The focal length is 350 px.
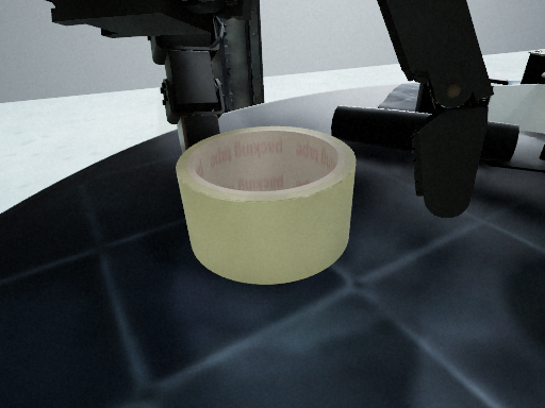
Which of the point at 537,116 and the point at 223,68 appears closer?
the point at 537,116

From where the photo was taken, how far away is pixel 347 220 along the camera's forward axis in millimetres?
183

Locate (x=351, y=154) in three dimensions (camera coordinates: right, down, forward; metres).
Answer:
(0.041, -0.026, 0.185)

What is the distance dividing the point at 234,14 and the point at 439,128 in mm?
73

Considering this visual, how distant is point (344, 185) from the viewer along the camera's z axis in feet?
0.538

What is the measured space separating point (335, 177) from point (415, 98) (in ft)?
1.017

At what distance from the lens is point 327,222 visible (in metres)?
0.165

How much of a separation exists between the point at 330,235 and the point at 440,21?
10.0cm

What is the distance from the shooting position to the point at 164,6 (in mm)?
103

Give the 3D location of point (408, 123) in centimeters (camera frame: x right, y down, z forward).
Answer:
(10.8, -6.4, 28.0)

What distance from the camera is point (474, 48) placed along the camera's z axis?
0.096 m

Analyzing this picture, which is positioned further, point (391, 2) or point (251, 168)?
point (251, 168)

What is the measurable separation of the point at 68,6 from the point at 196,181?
0.080 metres

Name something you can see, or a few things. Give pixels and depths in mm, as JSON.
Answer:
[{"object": "yellowish tape roll", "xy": [276, 176], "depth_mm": 236}]

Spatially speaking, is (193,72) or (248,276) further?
(193,72)

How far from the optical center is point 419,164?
0.358ft

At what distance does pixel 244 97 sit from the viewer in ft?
2.577

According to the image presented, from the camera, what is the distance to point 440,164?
106 millimetres
